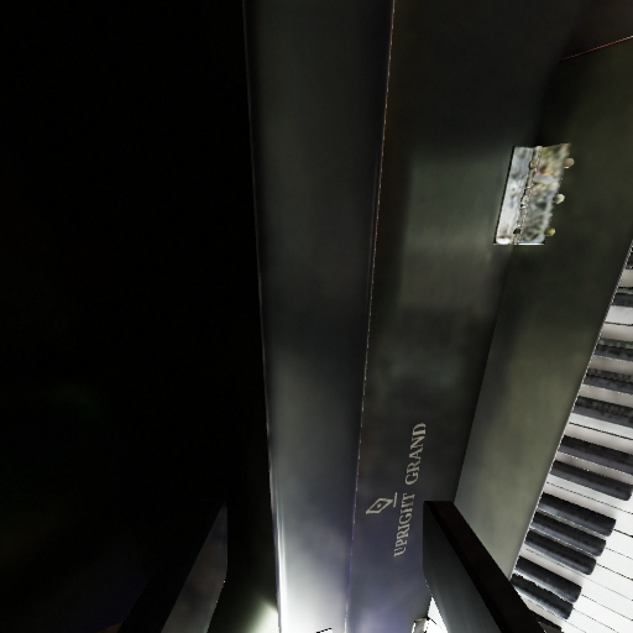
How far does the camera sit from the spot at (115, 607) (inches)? 3.4 in
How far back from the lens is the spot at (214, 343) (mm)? 110 mm
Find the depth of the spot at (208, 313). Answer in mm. 105 mm
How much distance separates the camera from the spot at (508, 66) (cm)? 9.8 cm
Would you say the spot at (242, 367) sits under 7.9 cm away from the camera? no
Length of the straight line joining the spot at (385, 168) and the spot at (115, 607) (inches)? 7.4 in
